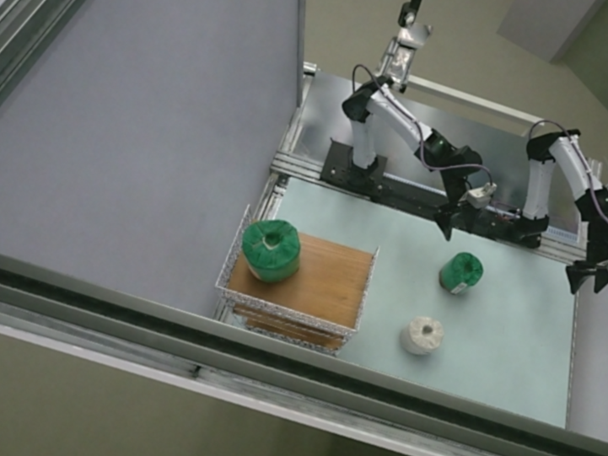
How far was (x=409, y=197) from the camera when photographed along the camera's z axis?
1471 millimetres

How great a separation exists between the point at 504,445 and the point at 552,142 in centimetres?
111.0

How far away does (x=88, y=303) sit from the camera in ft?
0.958

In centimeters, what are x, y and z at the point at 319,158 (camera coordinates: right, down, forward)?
(6.2, -25.9, 153.1)

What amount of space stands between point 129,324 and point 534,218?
1307mm

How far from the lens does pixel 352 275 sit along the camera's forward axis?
0.909 m

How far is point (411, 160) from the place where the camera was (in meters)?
1.542

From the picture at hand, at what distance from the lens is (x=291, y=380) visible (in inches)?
10.38

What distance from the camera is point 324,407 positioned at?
118.7 cm

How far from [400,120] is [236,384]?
0.889 metres

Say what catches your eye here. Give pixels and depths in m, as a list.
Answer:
- white wire shelf (265, 310): 0.887 m
- white wrapped paper roll (417, 339): 1.151 m
- green paper roll (454, 279): 1.233 m

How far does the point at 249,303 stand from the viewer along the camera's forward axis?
2.866ft

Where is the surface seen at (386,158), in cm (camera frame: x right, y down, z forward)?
(31.5, -26.3, 151.5)

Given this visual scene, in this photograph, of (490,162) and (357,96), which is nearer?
(357,96)

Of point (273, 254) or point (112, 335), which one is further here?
point (273, 254)

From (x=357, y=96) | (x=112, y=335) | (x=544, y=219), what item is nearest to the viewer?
(x=112, y=335)

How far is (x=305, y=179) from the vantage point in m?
1.492

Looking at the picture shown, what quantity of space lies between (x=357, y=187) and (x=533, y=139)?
583 mm
